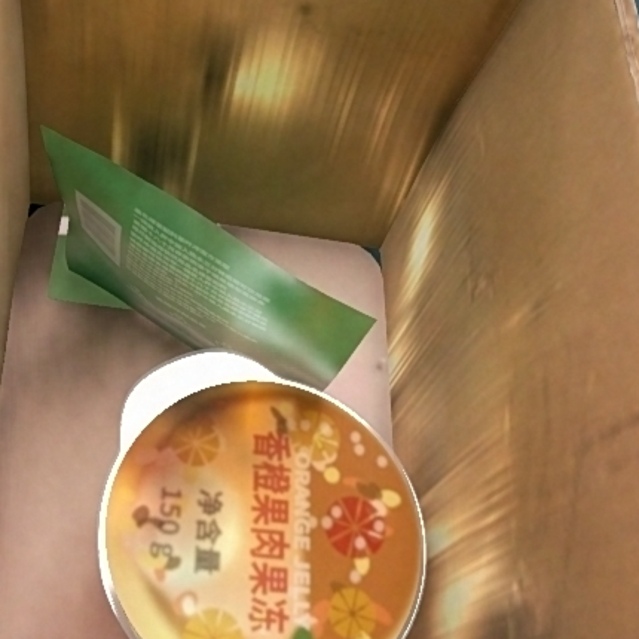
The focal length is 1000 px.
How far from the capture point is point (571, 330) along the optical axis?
0.210 m

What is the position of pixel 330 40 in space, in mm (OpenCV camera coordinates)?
(3, -73, 260)

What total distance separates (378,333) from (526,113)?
0.114 m

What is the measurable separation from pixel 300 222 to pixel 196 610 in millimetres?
146

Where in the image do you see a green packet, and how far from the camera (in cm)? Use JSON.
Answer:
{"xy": [73, 287], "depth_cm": 31.9}

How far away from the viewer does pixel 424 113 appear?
0.285 meters

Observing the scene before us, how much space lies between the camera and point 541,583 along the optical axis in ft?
0.687

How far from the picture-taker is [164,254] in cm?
25.0

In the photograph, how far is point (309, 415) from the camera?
0.267 m

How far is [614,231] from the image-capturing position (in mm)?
201

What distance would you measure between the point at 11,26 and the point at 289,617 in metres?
0.157

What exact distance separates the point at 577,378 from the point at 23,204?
0.185 metres

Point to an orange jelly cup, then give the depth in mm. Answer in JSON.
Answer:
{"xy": [289, 534], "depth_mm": 250}

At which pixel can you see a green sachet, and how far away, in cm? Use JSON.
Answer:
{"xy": [222, 294], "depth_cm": 25.2}

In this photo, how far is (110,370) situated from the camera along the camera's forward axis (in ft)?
1.022

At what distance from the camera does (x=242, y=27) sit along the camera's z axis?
256 millimetres

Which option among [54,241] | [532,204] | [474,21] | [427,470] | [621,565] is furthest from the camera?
[54,241]

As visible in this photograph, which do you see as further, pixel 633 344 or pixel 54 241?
pixel 54 241

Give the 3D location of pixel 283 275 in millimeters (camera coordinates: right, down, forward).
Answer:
(-8, -10, 229)

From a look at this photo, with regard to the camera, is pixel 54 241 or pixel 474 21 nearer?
pixel 474 21
